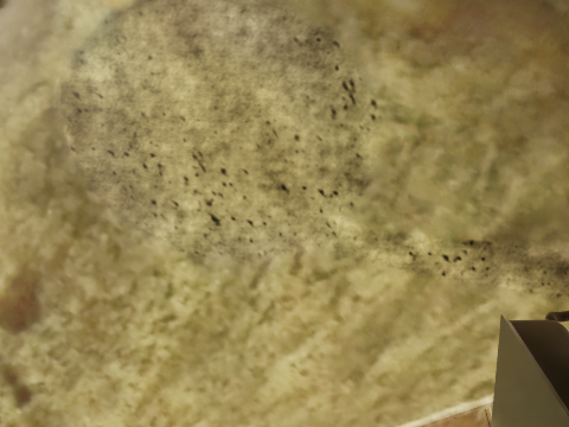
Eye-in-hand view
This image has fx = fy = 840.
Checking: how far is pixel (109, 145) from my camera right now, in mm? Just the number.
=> 481
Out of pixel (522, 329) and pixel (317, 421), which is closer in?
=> pixel (522, 329)
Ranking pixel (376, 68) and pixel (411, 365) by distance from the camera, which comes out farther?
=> pixel (411, 365)
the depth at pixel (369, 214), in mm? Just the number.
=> 510
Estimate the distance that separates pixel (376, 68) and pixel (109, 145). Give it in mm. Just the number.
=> 157
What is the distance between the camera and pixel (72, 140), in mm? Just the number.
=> 479
